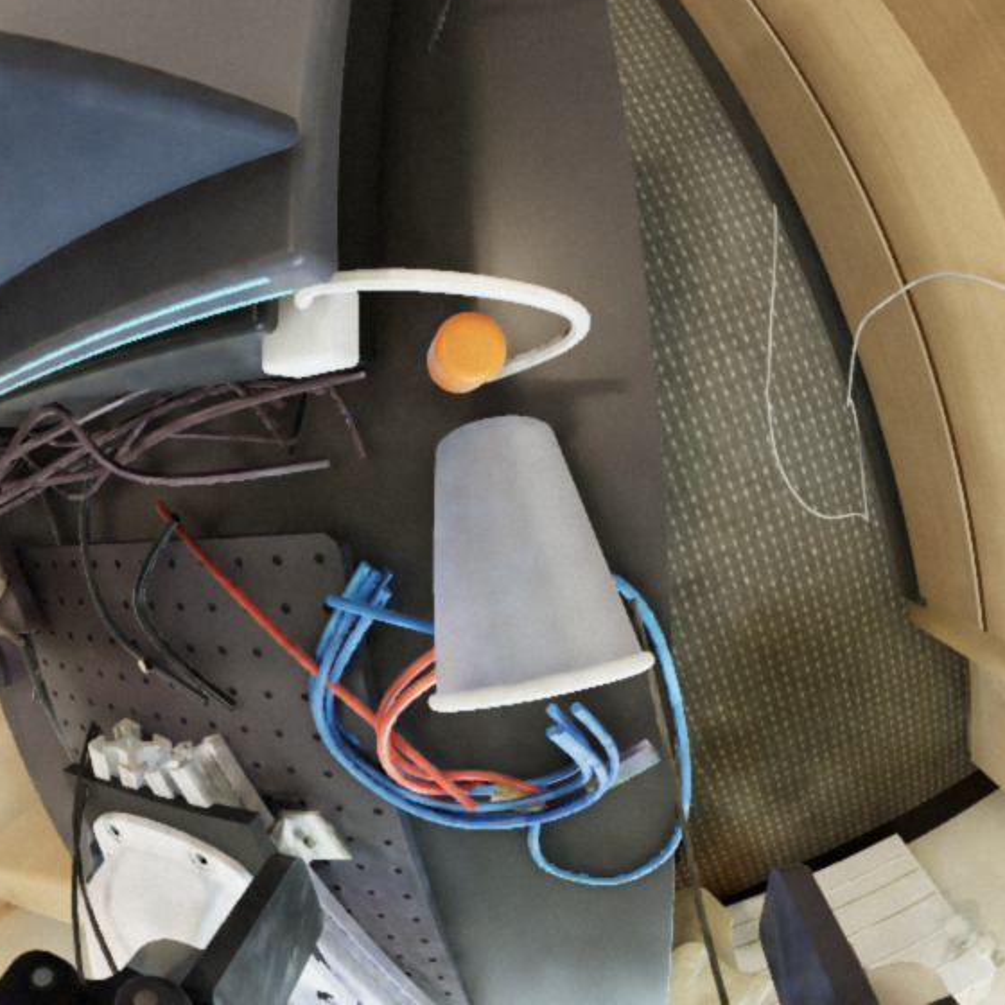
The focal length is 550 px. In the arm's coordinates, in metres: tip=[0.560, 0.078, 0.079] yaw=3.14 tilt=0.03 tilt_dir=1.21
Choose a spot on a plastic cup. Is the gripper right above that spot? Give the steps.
Plastic cup: pixel (548, 602)
Spot straight below the gripper: (560, 624)
Offset right in the image ≈ -0.002 m
Offset up in the image ≈ 0.031 m
Image right, in the arm's axes = (cos(yaw), sin(yaw)) = (cos(3.14), sin(3.14)) = (-1.000, 0.002)
Image up, in the arm's axes = (-sin(yaw), cos(yaw)) = (-0.002, -1.000)
Move = offset right * image right + offset up * image up = -0.002 * (-1.000, 0.002) + 0.031 * (-0.002, -1.000) = (0.002, -0.031) m
Target = tip + move = (0.560, 0.078) + (0.002, -0.031) = (0.562, 0.047) m
Distance to move = sqrt(0.002^2 + (-0.031)^2) = 0.031 m
Lined up (within 0.02 m)? 0.031 >= 0.02, so no
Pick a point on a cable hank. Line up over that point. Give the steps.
Cable hank: pixel (392, 711)
Spot straight below the gripper: (560, 624)
Offset right in the image ≈ -0.078 m
Offset up in the image ≈ -0.039 m
Image right, in the arm's axes = (cos(yaw), sin(yaw)) = (cos(3.14), sin(3.14)) = (-1.000, 0.002)
Image up, in the arm's axes = (-sin(yaw), cos(yaw)) = (-0.002, -1.000)
Move = offset right * image right + offset up * image up = -0.078 * (-1.000, 0.002) + (-0.039) * (-0.002, -1.000) = (0.078, 0.039) m
Target = tip + move = (0.560, 0.078) + (0.078, 0.039) = (0.638, 0.117) m
Distance to move = sqrt(0.078^2 + 0.039^2) = 0.087 m
Lined up already (within 0.02 m)? 0.087 >= 0.02, so no
